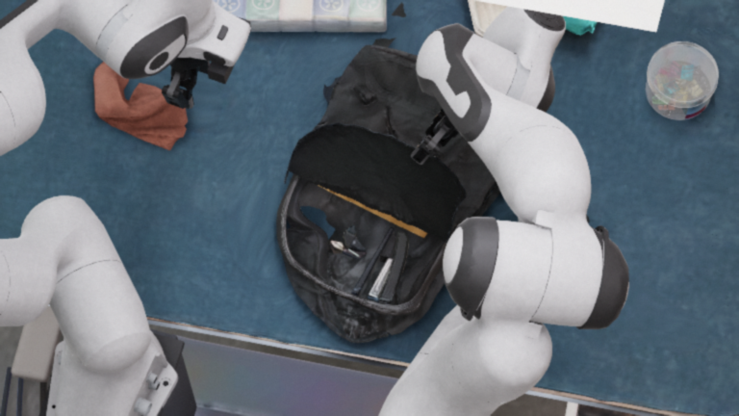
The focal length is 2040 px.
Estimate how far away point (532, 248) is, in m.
2.319
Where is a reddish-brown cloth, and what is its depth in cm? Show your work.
Position in the image: (165, 118)
Edge pixels: (94, 87), (185, 130)
Apparent size = sqrt((185 - 94)**2 + (130 - 87)**2) = 101 px
Actual size ~ 16.1 cm
Depth = focal length * actual size / apparent size = 2040 * 16.1 / 101 = 325.2 cm
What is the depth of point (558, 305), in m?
2.329
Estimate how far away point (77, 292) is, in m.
2.643
